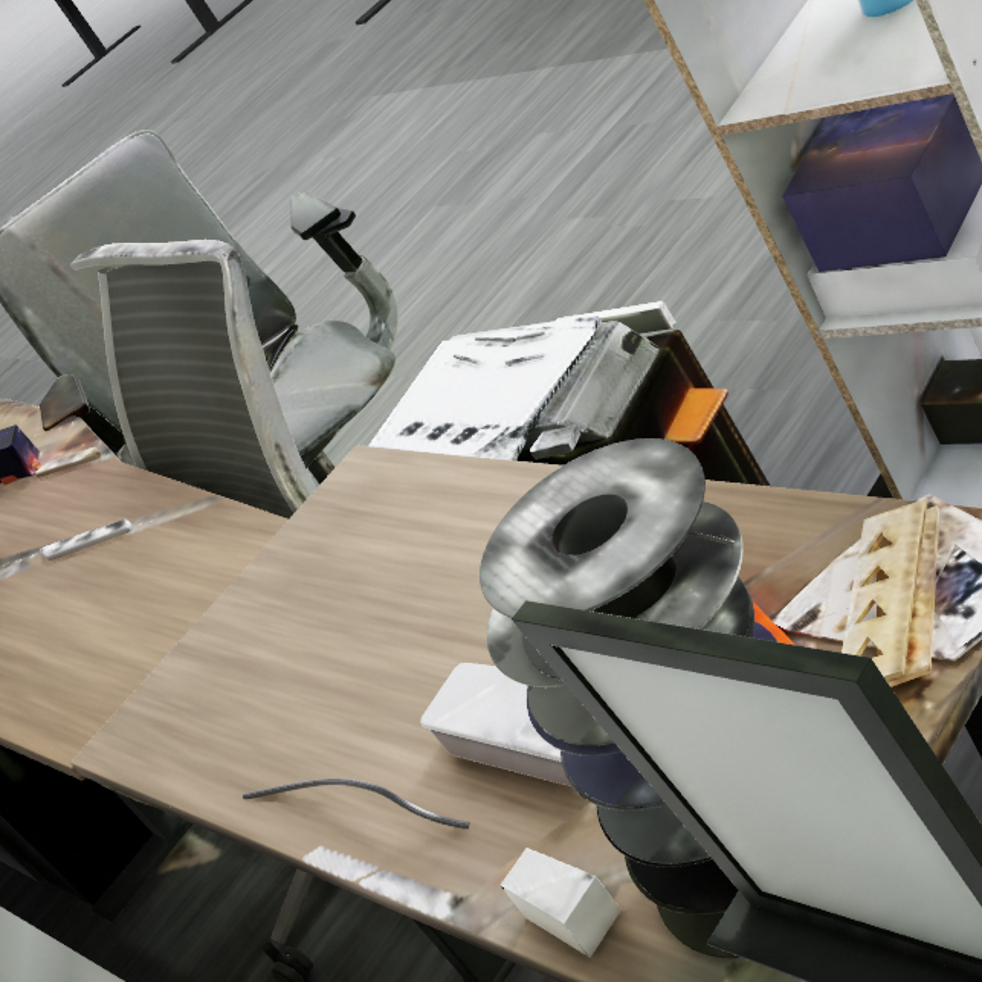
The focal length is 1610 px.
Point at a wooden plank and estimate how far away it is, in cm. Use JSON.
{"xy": [901, 555], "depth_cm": 164.7}
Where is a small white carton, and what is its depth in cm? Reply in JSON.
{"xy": [573, 895], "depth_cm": 147.8}
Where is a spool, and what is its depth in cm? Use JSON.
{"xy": [625, 787], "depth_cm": 132.4}
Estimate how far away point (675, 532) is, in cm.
119.1
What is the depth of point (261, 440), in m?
2.563
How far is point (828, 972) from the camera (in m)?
1.111
